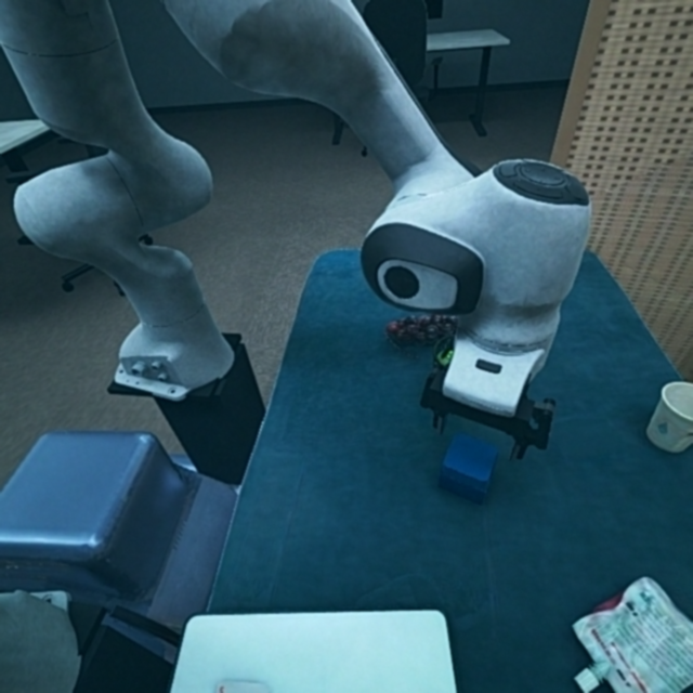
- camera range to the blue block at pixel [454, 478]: 0.556 meters
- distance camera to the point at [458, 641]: 0.456 meters
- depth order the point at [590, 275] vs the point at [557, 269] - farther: the point at [590, 275]
